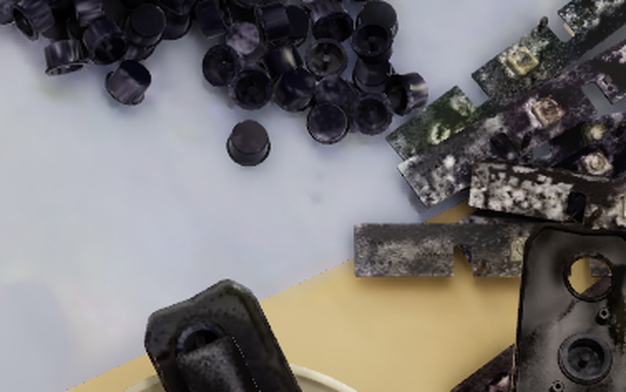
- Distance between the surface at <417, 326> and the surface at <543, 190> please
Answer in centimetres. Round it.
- 9cm
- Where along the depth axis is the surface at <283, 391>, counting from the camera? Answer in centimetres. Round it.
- 102cm
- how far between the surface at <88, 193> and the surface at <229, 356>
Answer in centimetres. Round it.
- 17cm
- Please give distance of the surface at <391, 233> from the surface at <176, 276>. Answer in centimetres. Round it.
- 10cm
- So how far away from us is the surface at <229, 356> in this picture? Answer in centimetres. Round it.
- 101cm
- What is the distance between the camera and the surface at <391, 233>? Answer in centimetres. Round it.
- 113cm
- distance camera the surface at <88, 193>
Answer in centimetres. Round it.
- 114cm
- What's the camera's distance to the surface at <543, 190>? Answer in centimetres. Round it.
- 114cm
